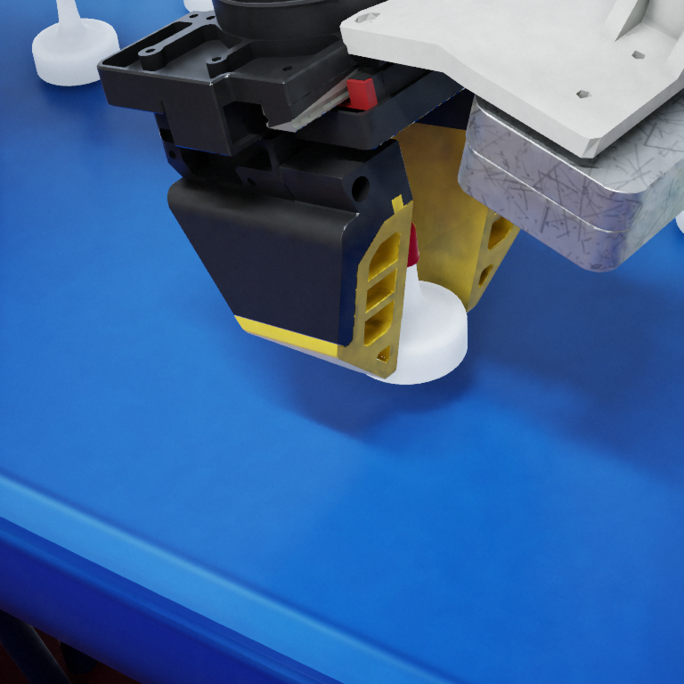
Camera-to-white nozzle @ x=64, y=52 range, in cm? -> 57.2
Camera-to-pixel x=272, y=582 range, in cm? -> 38.3
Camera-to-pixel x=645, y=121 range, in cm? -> 31.8
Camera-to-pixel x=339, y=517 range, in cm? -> 39.7
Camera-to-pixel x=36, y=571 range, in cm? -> 40.5
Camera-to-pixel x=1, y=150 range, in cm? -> 54.7
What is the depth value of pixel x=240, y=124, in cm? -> 34.6
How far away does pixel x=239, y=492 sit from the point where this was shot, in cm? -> 40.7
